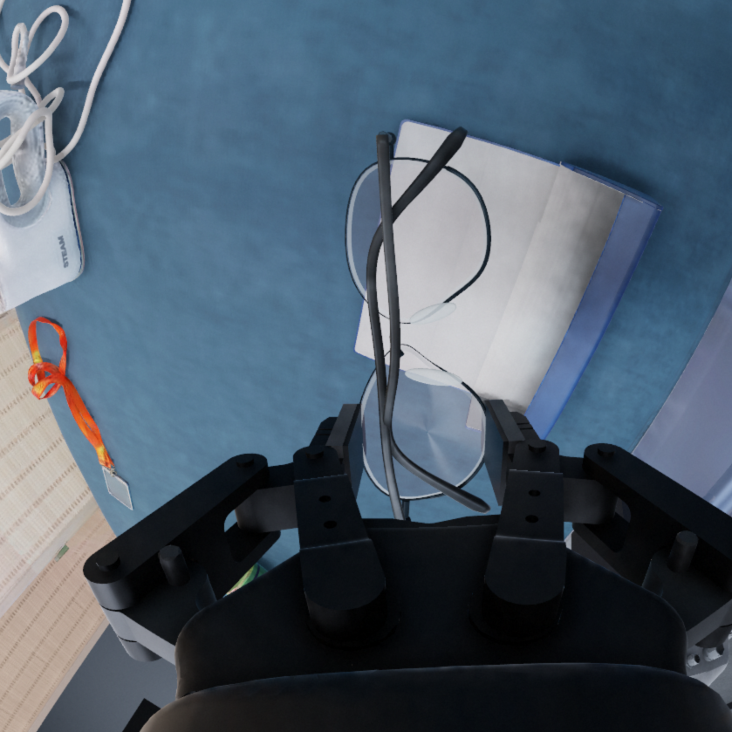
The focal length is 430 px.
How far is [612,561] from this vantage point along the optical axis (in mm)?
89

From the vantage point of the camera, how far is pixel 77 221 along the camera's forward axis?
0.318m

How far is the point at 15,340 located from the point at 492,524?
1.030 meters

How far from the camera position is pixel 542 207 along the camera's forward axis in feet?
0.663

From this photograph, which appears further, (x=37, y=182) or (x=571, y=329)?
(x=37, y=182)

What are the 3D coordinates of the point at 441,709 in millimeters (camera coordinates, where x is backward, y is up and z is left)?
(-22, -23, -5)

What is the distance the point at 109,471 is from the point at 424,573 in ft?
2.174

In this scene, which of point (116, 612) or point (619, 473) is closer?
point (116, 612)

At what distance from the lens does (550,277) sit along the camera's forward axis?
0.727 feet

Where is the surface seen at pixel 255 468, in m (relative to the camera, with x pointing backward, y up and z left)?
(-0.108, -0.027, 0.029)

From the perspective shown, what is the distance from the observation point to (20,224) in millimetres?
268

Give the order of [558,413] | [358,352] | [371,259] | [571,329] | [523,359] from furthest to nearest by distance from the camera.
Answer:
[358,352] → [523,359] → [558,413] → [571,329] → [371,259]

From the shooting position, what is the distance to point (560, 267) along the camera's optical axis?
0.710 feet

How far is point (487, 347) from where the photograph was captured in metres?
0.259

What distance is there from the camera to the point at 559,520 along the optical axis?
7.0 centimetres

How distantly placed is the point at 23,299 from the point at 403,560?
0.391 m

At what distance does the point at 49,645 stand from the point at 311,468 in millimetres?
1405
